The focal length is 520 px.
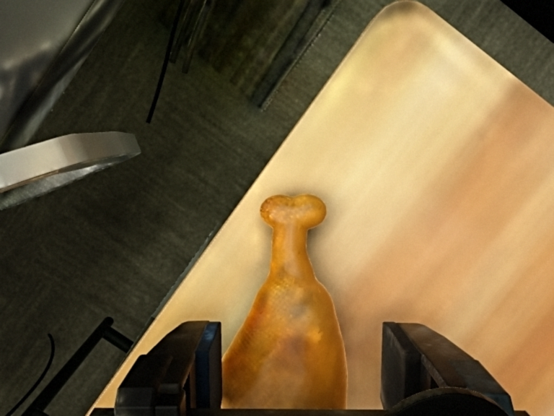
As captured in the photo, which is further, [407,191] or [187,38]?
[187,38]

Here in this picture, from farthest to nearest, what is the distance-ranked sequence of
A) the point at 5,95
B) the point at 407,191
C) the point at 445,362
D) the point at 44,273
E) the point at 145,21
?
the point at 44,273
the point at 145,21
the point at 5,95
the point at 407,191
the point at 445,362

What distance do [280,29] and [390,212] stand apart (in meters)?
0.58

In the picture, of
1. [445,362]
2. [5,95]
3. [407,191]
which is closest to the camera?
[445,362]

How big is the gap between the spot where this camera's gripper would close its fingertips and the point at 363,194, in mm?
59

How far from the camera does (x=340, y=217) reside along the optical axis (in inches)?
7.08

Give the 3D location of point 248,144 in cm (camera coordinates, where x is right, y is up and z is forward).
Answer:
(-4.0, 9.0, 73.1)

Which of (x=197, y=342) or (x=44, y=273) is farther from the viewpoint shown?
(x=44, y=273)

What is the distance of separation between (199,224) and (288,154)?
582 mm

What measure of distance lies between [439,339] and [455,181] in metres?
0.06

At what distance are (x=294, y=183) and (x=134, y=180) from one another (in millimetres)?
595

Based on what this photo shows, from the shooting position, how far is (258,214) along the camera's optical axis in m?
0.18

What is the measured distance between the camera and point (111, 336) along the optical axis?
20.53 inches

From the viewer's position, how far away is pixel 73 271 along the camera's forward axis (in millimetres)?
752

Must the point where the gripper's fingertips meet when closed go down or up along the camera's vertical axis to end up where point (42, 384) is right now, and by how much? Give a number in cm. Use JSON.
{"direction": "down", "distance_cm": 21.8}

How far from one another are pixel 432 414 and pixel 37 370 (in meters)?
0.80

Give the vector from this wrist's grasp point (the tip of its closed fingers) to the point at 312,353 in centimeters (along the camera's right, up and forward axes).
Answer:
(0.3, 0.2, -0.4)

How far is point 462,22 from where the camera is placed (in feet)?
2.34

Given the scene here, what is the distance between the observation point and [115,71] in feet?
2.34

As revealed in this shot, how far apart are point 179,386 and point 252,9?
0.67 m

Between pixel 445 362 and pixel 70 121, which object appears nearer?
pixel 445 362

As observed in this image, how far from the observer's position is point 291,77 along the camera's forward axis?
71.9 centimetres

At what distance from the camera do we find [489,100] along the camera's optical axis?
175 mm

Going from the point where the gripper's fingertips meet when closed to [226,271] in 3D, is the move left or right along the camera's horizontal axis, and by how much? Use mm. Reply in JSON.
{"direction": "left", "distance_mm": 25}

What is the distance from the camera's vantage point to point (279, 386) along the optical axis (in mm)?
152

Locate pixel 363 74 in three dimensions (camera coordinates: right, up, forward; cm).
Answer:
(2.9, 4.5, 17.3)

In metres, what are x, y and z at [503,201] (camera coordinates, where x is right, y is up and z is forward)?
(0.078, 0.002, 0.180)
